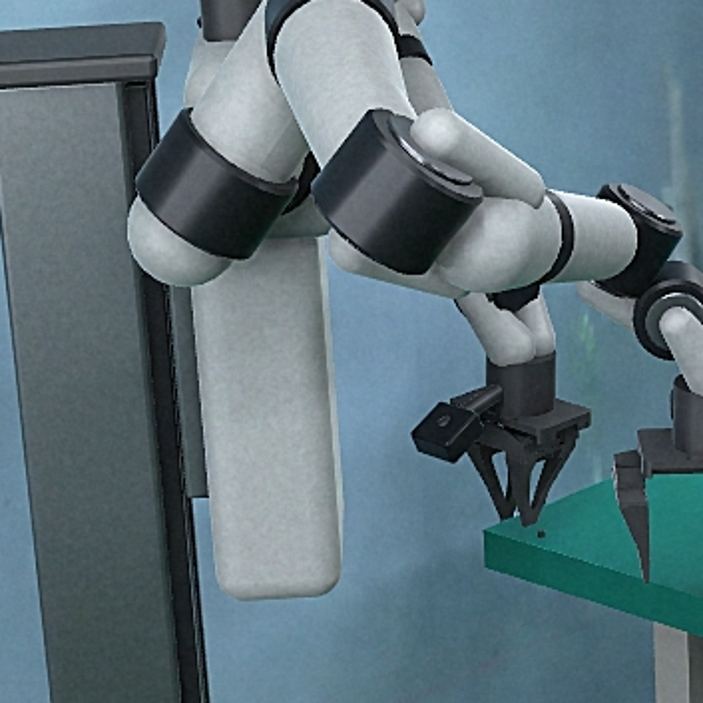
How far from the camera would you say the spot at x=508, y=696 is? [meters]
about 3.26 m

How far from the camera would you say the spot at x=696, y=194 is? [meters]
about 3.31 m

How far from the camera would you say the spot at x=46, y=542 is? [meters]
about 2.39 m

How far from the camera would you say the spot at x=536, y=379 is? [meters]
about 2.57 m

How far from the camera would you say the spot at x=190, y=235 is? [meters]
about 2.17 m

How far from the camera would you say the spot at x=74, y=472 is? [meters]
about 2.38 m

